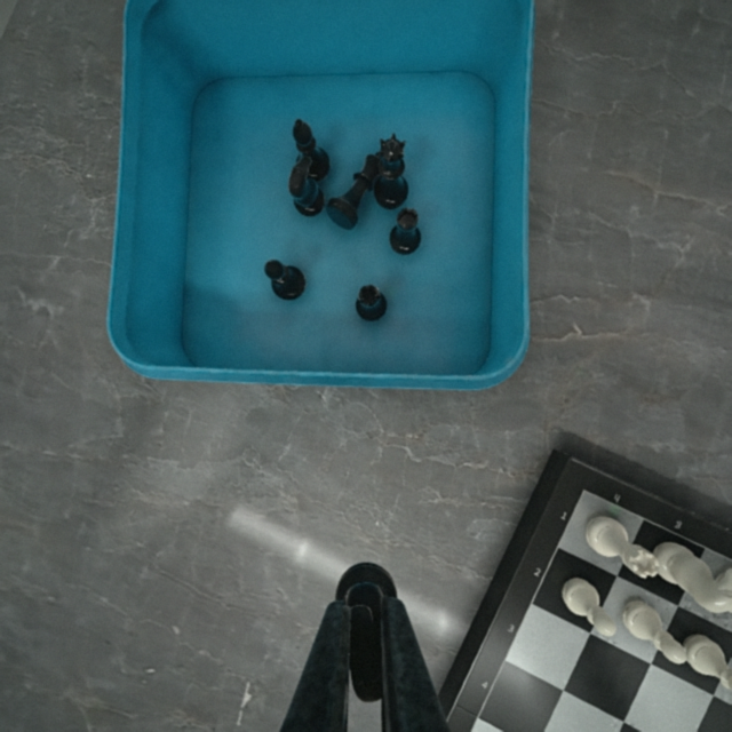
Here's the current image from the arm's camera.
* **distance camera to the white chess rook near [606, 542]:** 16 cm
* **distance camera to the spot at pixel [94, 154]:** 21 cm
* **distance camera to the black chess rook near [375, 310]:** 18 cm
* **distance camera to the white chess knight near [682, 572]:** 15 cm
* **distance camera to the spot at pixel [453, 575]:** 19 cm
